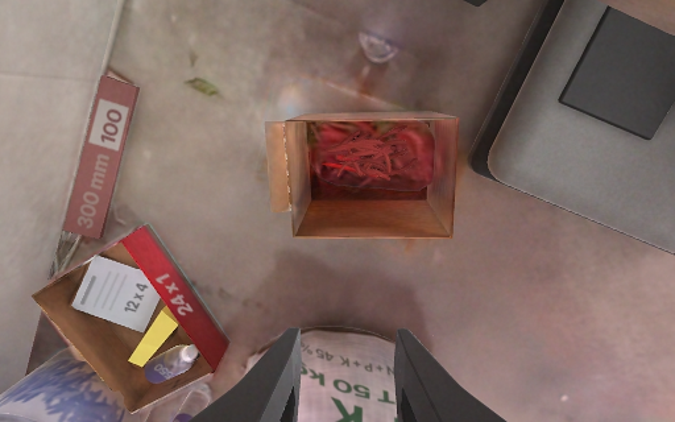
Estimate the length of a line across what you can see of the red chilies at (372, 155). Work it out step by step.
Actual span ≈ 22.5 cm
Edge pixels: (310, 155), (433, 155)
Span in pixels = 433 - 310 = 123 px
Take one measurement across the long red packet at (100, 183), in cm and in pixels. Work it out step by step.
Actual span ≈ 7.8 cm
Edge pixels: (76, 177), (114, 187)
Span in pixels = sqrt((114 - 76)^2 + (187 - 177)^2) = 39 px
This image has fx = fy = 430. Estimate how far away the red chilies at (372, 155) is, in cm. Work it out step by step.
Depth = focal length * actual span / span in pixels = 430 * 22.5 / 123 = 78.7 cm
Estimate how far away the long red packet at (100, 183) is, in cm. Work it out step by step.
Depth = focal length * actual span / span in pixels = 430 * 7.8 / 39 = 86.0 cm
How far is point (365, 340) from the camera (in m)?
0.87
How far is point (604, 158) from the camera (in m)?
0.63
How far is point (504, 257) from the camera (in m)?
0.89
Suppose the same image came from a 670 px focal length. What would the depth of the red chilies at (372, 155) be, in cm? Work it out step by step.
Depth = focal length * actual span / span in pixels = 670 * 22.5 / 123 = 122.6 cm
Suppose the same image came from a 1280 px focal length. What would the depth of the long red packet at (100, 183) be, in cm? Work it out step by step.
Depth = focal length * actual span / span in pixels = 1280 * 7.8 / 39 = 256.0 cm
